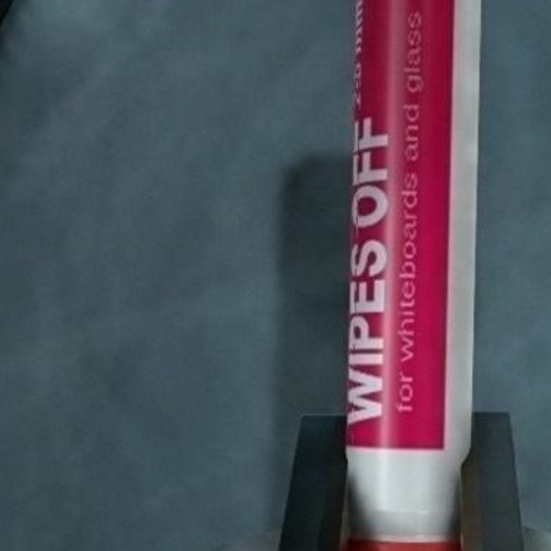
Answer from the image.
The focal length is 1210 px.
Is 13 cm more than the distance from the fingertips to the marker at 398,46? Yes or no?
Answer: Yes
